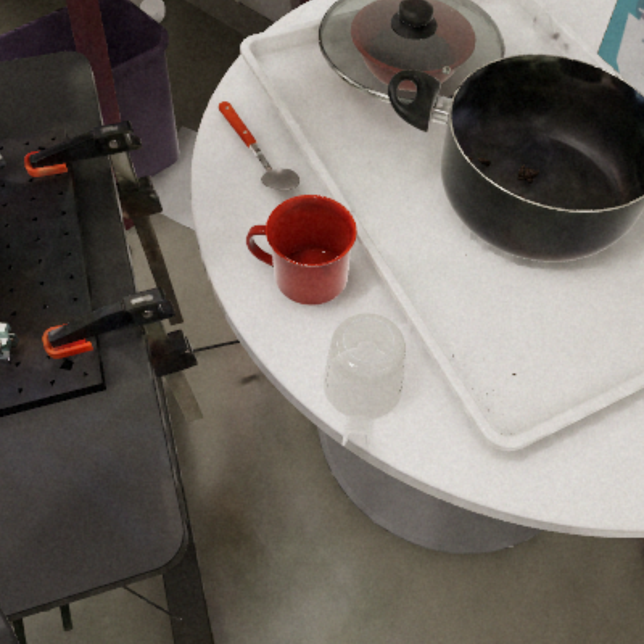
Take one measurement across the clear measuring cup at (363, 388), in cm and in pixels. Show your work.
Physical size ≈ 11.3 cm
Edges: (361, 435), (367, 312)
Size in the image = √((367 - 361)² + (435 - 312)²) = 123 px
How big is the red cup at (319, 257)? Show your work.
Physical size ≈ 10.9 cm
Edges: (277, 206), (344, 286)
Size in the image = √((344 - 277)² + (286 - 206)²) = 104 px
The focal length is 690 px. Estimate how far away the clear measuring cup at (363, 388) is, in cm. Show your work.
Distance from the camera = focal length · physical size / size in the image = 690 · 11.3 / 123 = 63.4 cm
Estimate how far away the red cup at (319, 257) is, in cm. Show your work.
Distance from the camera = focal length · physical size / size in the image = 690 · 10.9 / 104 = 72.3 cm
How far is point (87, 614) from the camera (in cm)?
125.5
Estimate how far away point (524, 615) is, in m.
1.301
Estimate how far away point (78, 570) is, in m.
0.496
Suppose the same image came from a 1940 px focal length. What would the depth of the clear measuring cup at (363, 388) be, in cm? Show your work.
Distance from the camera = focal length · physical size / size in the image = 1940 · 11.3 / 123 = 178.2 cm
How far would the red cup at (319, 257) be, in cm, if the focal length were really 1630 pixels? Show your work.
Distance from the camera = focal length · physical size / size in the image = 1630 · 10.9 / 104 = 170.8 cm
